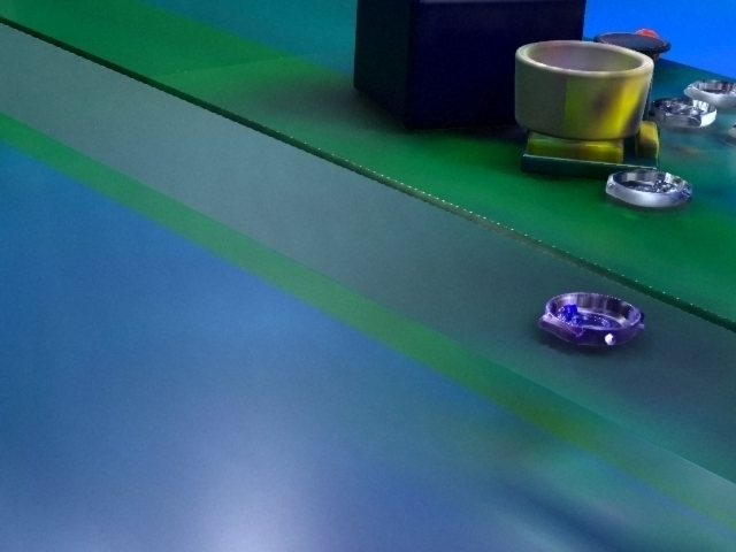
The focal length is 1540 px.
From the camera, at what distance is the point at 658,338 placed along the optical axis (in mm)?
726

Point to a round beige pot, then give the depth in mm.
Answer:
(547, 100), 923 mm

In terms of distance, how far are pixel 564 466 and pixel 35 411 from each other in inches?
8.30

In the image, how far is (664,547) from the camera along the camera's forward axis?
1.786ft

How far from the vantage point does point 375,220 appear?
0.86 m

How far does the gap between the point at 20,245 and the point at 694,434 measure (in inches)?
13.92

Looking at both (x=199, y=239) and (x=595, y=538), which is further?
(x=199, y=239)

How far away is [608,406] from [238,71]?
0.55 m

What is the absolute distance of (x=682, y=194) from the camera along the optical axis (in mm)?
888

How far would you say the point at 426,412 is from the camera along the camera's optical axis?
2.077 ft

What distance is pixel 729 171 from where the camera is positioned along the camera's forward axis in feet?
3.17

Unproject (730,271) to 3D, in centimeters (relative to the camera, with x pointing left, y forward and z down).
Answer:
(-18.9, 80.3, -0.2)

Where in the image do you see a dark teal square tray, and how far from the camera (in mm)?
[575, 158], 929 mm

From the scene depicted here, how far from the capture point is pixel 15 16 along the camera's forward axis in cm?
125.7

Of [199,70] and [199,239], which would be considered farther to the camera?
[199,70]

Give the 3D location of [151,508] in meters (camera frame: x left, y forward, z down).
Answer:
(0.077, 0.551, 0.083)

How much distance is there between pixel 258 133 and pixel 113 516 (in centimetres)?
49.0

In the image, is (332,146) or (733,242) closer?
(733,242)

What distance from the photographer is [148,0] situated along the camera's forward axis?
1.34 meters
